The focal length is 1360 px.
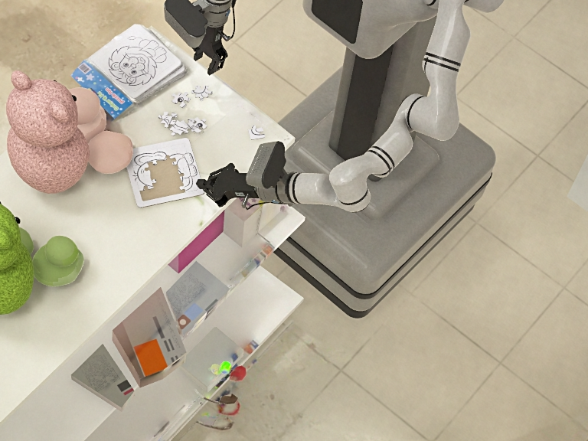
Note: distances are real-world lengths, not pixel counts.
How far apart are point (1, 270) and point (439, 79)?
863mm

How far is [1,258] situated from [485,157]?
1.638m

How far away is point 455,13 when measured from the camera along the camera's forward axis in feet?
8.173

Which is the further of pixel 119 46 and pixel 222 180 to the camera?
pixel 119 46

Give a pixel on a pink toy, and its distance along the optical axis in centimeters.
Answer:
[47, 162], 252.9 centimeters

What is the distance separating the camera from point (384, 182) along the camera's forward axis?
3478 millimetres

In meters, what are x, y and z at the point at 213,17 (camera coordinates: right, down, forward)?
(-0.149, -0.375, 2.516)

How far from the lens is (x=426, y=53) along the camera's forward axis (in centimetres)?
252.9

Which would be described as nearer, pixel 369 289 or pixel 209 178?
pixel 209 178

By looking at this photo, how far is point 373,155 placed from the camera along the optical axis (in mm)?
2487

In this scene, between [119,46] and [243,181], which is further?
[119,46]

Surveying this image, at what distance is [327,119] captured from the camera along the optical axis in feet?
11.682

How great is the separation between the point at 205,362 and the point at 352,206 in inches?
43.29

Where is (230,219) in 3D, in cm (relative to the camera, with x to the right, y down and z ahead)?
(-14.2, -0.3, 306.0)

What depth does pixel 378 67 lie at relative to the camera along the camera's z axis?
3102 millimetres

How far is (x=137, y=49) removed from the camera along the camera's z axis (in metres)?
2.823

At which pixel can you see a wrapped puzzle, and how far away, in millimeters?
(135, 68), 2799 millimeters

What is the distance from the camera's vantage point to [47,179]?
254.9 cm

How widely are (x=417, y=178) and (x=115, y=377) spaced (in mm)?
1019
